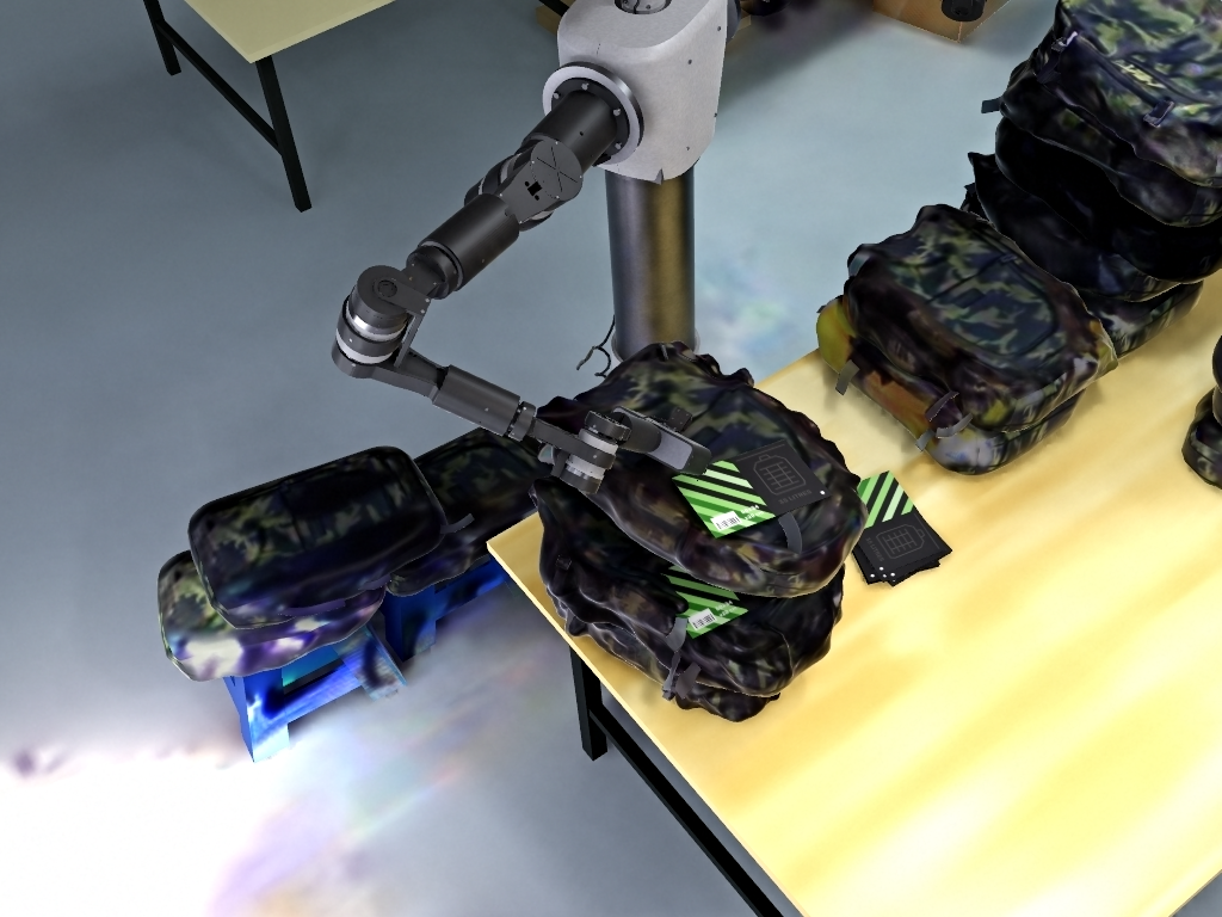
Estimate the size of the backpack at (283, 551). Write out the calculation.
Physical span ~ 51.4 cm
Endpoints: (200, 579), (437, 500)
Span in the image = sqrt((437 - 200)**2 + (579 - 500)**2) = 250 px
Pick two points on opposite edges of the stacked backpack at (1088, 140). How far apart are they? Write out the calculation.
Physical span ~ 47.1 cm
Endpoints: (1009, 77), (1197, 226)
Span in the image = sqrt((1197 - 1009)**2 + (226 - 77)**2) = 240 px
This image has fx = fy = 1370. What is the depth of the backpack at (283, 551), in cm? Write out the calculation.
Depth = focal length * physical span / span in the image = 1370 * 51.4 / 250 = 281.7 cm
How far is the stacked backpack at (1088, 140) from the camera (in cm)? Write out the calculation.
Depth = focal length * physical span / span in the image = 1370 * 47.1 / 240 = 268.9 cm
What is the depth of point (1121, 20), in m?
2.50
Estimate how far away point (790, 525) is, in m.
1.96
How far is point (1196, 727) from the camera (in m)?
2.20
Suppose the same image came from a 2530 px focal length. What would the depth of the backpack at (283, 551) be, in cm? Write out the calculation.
Depth = focal length * physical span / span in the image = 2530 * 51.4 / 250 = 520.2 cm
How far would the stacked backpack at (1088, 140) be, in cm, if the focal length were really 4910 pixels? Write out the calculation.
Depth = focal length * physical span / span in the image = 4910 * 47.1 / 240 = 963.6 cm
